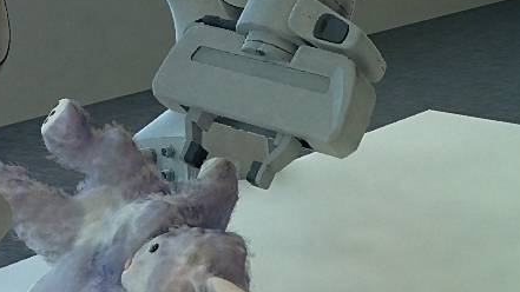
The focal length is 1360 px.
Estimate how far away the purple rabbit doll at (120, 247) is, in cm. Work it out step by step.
Physical size ≈ 16.8 cm
Edges: (47, 272), (236, 208)
Size in pixels = √((236 - 47)² + (272 - 208)²) = 200 px
Depth = focal length · physical size / size in pixels = 1360 · 16.8 / 200 = 114.2 cm
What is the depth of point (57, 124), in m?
1.134
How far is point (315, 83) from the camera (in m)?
1.118
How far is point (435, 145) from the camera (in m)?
1.835
